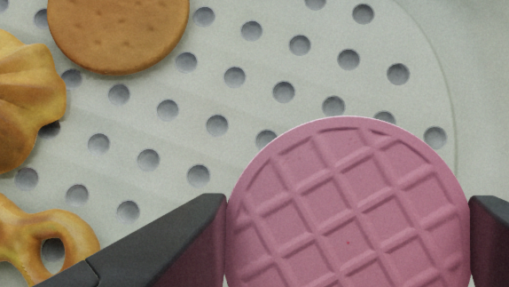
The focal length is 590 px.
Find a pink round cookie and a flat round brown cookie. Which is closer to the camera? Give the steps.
Pink round cookie: at (314, 231), depth: about 10.3 cm
Flat round brown cookie: at (134, 30), depth: about 18.1 cm
Compare the depths: 10.3 < 18.1
Answer: pink round cookie
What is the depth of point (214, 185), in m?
0.174
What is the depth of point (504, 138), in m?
0.178
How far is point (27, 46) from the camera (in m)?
0.177
